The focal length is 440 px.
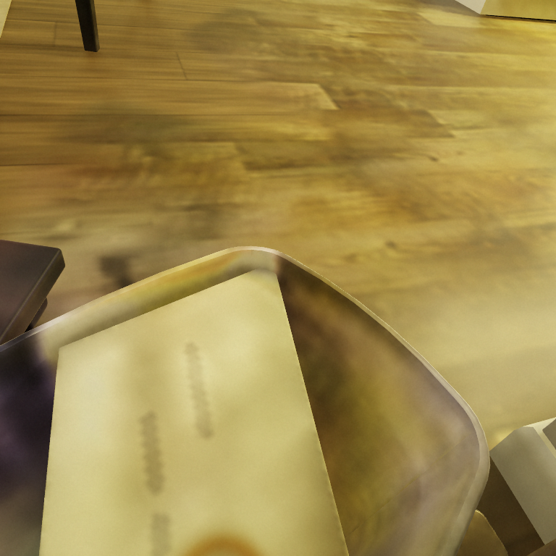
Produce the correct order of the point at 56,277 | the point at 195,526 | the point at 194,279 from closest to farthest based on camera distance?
the point at 195,526
the point at 194,279
the point at 56,277

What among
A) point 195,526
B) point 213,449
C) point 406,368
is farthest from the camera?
point 406,368

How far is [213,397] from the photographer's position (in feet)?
0.695

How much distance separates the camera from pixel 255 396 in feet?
0.706

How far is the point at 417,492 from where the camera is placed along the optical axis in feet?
0.785

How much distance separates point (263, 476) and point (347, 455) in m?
0.129

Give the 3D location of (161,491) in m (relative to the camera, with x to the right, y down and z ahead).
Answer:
(-0.047, 0.087, 0.179)

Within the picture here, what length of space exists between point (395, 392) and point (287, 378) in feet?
0.220

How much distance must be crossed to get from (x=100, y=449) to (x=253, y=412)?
0.223 feet

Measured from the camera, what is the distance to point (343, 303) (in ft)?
0.837

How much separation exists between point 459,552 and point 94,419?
0.359 metres

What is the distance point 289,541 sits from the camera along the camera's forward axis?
17.4cm

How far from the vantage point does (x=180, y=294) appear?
0.259 m

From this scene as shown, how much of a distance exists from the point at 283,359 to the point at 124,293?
0.297 ft

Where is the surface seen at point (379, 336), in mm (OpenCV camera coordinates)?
(56, 32, 245)

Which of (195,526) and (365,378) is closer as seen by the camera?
(195,526)

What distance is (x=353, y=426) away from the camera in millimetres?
286

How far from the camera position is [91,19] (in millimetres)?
1081

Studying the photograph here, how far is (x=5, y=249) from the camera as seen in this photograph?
0.471 meters

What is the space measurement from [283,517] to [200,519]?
33 mm

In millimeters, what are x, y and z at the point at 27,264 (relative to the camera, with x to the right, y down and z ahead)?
(-261, -14, 461)

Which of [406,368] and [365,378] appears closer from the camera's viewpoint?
[406,368]

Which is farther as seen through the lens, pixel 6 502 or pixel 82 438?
pixel 6 502
